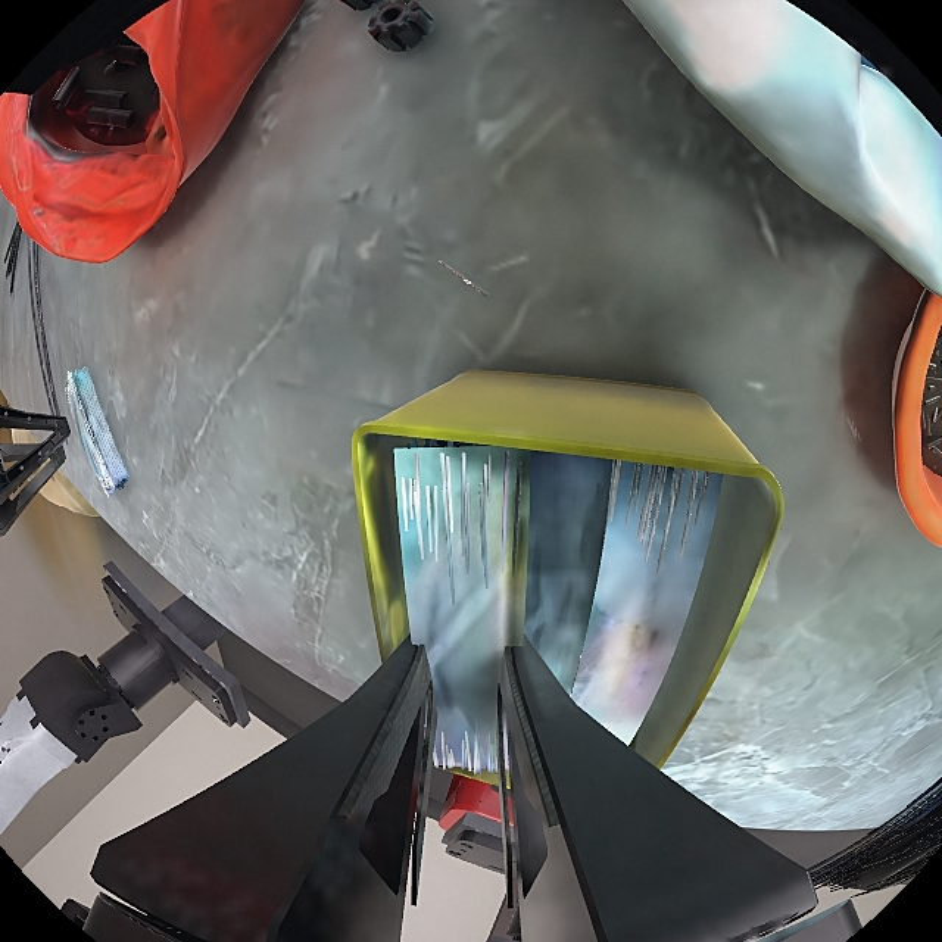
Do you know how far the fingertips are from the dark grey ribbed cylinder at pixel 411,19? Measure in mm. 185 mm
